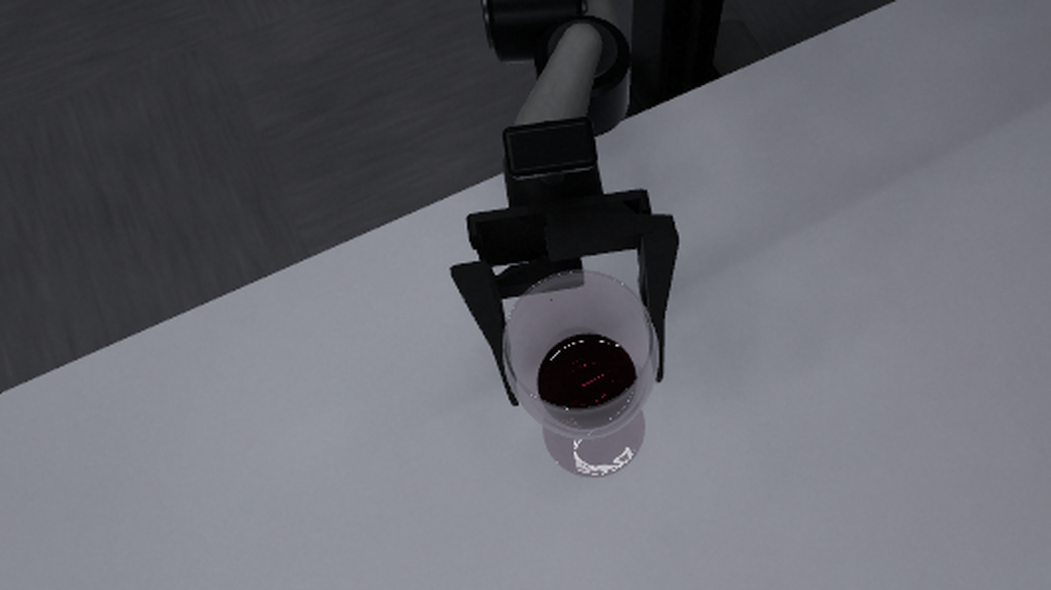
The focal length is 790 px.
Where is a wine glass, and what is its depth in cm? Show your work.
Position in the image: (582, 410)
Edges: (505, 373), (656, 373)
Size in pixels = 656 - 505 = 151 px
Actual size ≈ 7.5 cm
Distance = focal length × actual size / size in pixels = 790 × 7.5 / 151 = 39.2 cm
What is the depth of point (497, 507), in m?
0.605
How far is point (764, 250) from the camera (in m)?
0.684
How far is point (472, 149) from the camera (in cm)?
161.0
